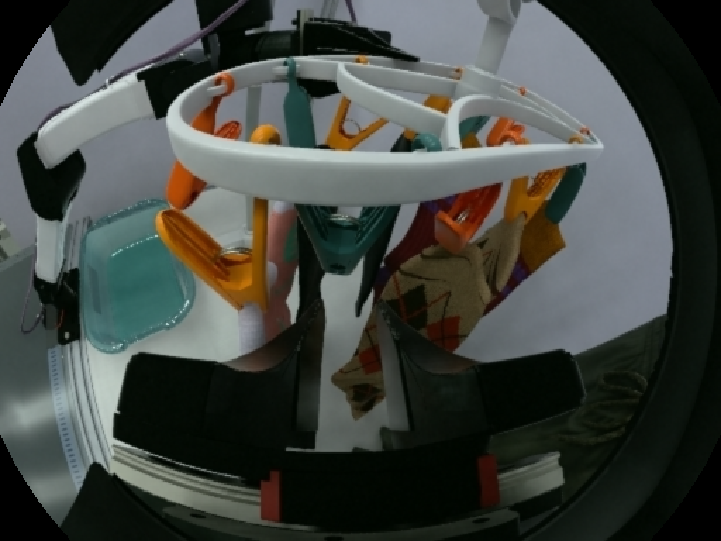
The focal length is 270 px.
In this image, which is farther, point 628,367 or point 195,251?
point 628,367

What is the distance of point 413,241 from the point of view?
31.2 centimetres

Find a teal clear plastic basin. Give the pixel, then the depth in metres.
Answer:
[154,283], 0.483 metres

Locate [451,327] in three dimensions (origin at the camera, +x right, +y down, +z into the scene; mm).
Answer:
(60, 38, 171)

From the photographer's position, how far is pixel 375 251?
12.36 inches

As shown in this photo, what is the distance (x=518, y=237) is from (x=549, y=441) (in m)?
0.16

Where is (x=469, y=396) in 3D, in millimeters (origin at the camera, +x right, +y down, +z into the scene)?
(16, 18, 35)

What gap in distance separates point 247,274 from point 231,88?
0.08 metres

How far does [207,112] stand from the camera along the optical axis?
0.10 metres

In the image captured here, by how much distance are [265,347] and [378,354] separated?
0.15 meters

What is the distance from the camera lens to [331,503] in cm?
2.5

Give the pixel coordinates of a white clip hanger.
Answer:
[196,155]

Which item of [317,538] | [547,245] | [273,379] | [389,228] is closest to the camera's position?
[317,538]

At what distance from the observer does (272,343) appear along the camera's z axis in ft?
0.29

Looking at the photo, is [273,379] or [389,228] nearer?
[273,379]

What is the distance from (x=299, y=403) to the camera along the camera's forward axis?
7.9cm

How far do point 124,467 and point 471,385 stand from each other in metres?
0.06

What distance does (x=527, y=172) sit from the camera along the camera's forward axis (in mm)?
83

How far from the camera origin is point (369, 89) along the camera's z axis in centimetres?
8.8
